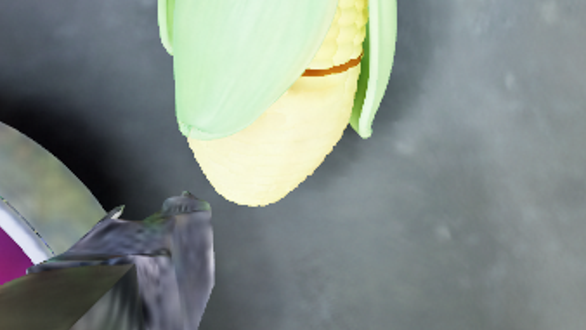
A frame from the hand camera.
(1) Work out how far the spot at (470, 224) is from the camera's viewpoint.
1. 242 mm 2. 412 mm
Solution: 1
(2) Work out how far the spot at (130, 193) is from the camera's viewpoint.
1. 420 mm 2. 670 mm 3. 165 mm 4. 263 mm
Solution: 4
(3) Work out how far the spot at (33, 37) is from the camera's viewpoint.
1. 254 mm 2. 95 mm 3. 58 mm 4. 155 mm
Solution: 1
(4) Work out how far the spot at (177, 290) is from the camera's viewpoint.
1. 129 mm 2. 270 mm 3. 563 mm
Solution: 1
(5) Work out how far the spot at (427, 280) is from the camera's viewpoint.
1. 147 mm 2. 251 mm 3. 427 mm
Solution: 2
